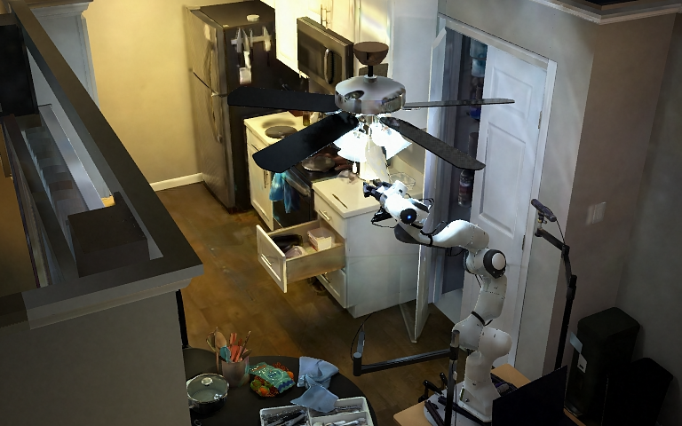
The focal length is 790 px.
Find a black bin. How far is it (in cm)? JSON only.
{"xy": [626, 394], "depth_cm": 426.5}
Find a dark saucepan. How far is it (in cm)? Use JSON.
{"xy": [194, 405], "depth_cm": 366.2}
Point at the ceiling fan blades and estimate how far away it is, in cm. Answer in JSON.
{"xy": [277, 158], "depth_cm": 288.6}
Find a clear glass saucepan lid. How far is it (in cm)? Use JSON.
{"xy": [201, 386], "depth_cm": 371.0}
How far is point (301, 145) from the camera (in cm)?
297.0
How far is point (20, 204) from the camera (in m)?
3.711
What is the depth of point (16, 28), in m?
3.411
